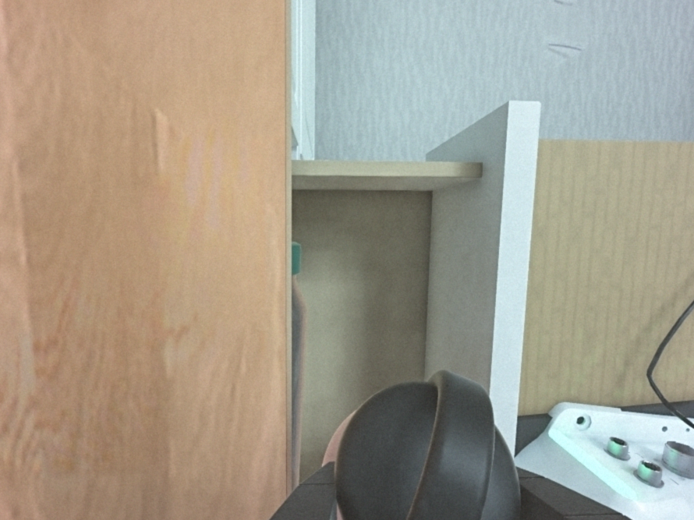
Looking through the camera, the point at column 663, row 132 is about 926 millimeters away.
How much farther the point at column 510, row 348 is than the point at column 168, row 58 from the camera: 60 millimeters.
Between the point at column 593, row 249 and the point at column 228, row 383, the one that comes first in depth is the point at column 228, row 383.
The point at column 118, row 150 appears at a camera distance of 135 millimeters.
The vector from the point at column 510, row 348 to the point at column 593, row 249 has a length of 182 millimeters.
Seen from the camera, the point at column 609, row 305 lies at a depth of 318 millimeters.
